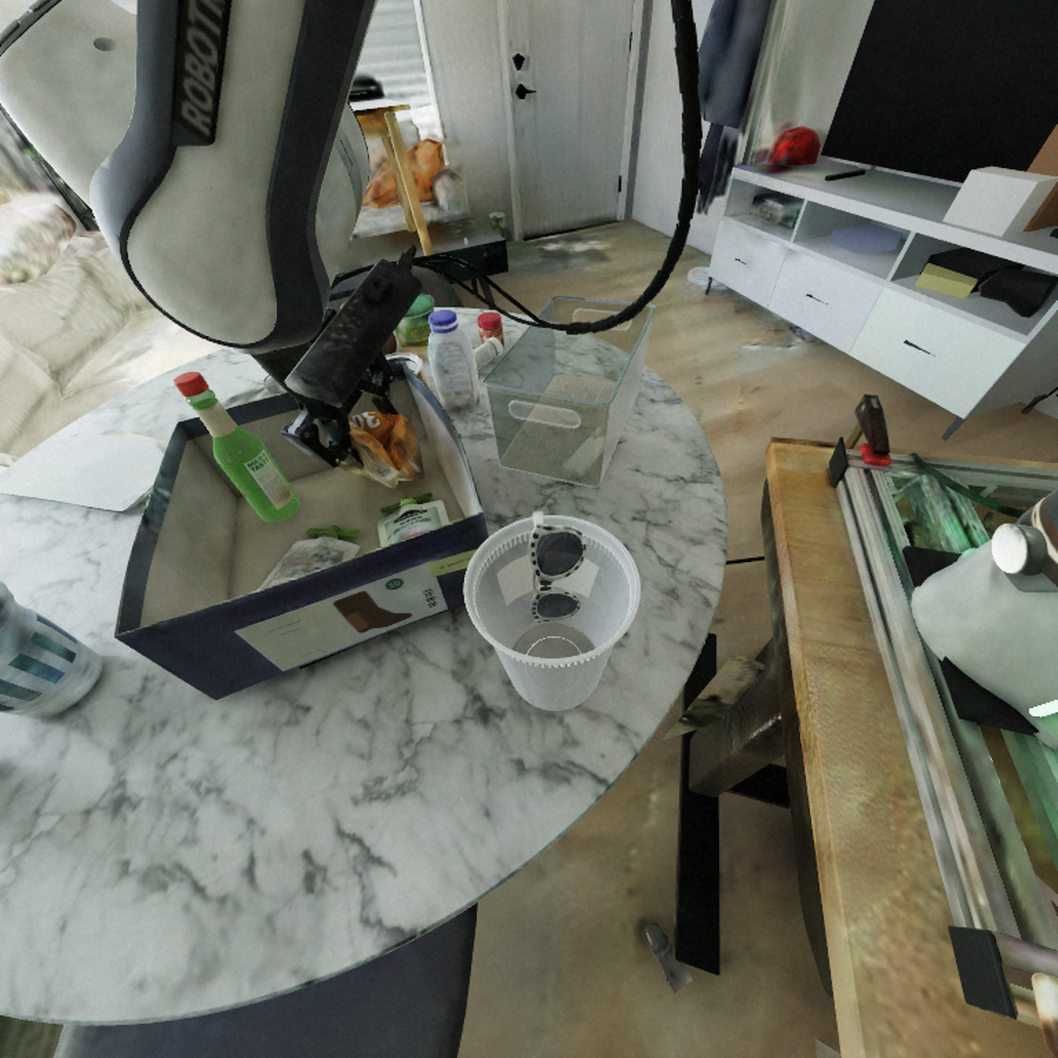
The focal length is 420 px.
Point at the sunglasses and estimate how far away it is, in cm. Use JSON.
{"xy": [565, 557], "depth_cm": 32.4}
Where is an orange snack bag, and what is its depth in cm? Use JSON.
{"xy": [386, 433], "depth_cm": 50.5}
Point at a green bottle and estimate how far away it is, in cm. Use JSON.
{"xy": [256, 478], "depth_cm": 47.5}
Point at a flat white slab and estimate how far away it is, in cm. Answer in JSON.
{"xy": [65, 467], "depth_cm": 61.5}
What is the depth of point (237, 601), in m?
0.302
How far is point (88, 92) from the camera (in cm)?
21.7
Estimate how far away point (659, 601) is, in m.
0.427
